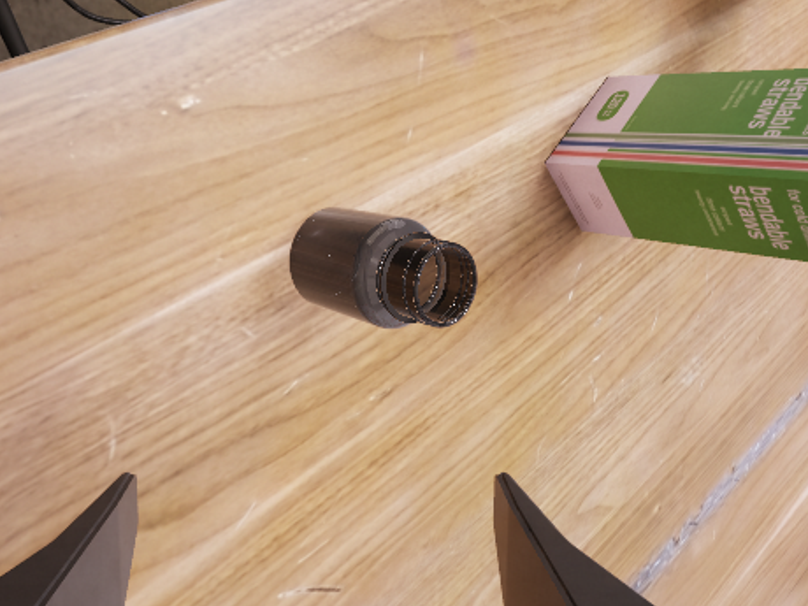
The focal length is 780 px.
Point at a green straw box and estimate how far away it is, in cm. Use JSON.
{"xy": [764, 143], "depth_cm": 36.1}
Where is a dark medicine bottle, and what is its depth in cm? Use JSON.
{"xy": [348, 255], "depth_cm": 31.2}
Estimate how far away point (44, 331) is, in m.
0.290
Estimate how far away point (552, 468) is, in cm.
48.4
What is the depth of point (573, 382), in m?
0.487
